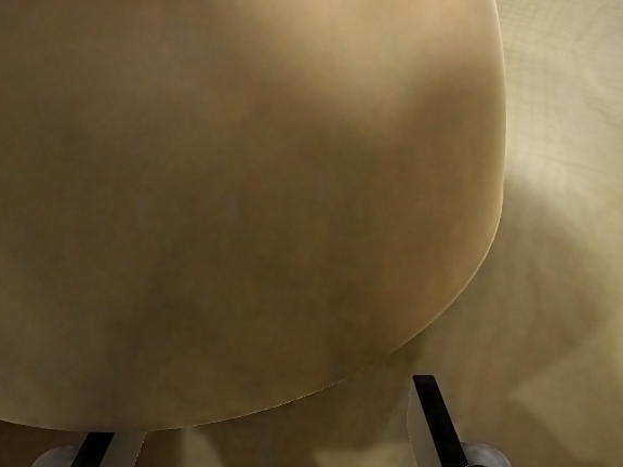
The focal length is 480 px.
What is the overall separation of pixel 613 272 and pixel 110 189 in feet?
0.728

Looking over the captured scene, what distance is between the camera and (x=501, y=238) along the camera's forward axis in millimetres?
233

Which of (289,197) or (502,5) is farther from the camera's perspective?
(502,5)

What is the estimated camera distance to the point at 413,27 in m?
0.111

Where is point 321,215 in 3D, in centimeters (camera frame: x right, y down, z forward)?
(0.2, -0.4, 10.9)

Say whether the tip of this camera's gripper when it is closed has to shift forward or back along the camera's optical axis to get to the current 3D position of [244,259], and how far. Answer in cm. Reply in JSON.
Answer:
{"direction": "back", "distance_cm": 6.4}

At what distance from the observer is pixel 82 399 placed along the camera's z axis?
119mm

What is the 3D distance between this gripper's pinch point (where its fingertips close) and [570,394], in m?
0.116

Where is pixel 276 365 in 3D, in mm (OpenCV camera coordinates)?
(-9, 34, 123)

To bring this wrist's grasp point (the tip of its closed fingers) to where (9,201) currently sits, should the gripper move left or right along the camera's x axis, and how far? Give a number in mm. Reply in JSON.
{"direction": "left", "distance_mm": 48}

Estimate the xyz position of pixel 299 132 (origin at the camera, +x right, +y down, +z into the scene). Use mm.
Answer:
(-3, -21, 100)

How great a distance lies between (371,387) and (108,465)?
10.1 centimetres

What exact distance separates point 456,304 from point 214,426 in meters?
0.113

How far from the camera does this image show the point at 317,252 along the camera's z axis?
11.2 centimetres

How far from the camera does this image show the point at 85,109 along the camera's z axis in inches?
3.51

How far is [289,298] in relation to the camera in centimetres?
11.4

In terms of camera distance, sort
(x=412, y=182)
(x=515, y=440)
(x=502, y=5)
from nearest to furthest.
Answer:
(x=412, y=182) → (x=515, y=440) → (x=502, y=5)

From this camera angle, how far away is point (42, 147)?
0.090 m

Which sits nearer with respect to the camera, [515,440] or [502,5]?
[515,440]

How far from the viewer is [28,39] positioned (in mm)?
87

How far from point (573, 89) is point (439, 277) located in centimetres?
22.1

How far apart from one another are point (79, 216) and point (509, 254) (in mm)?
193

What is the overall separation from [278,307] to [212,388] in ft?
0.093

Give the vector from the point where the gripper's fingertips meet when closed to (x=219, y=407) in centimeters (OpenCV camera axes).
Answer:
(-1.3, -0.4, -4.4)

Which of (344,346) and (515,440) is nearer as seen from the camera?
(344,346)

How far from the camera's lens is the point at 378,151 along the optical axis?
0.364ft

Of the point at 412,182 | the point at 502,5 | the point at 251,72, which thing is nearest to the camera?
the point at 251,72
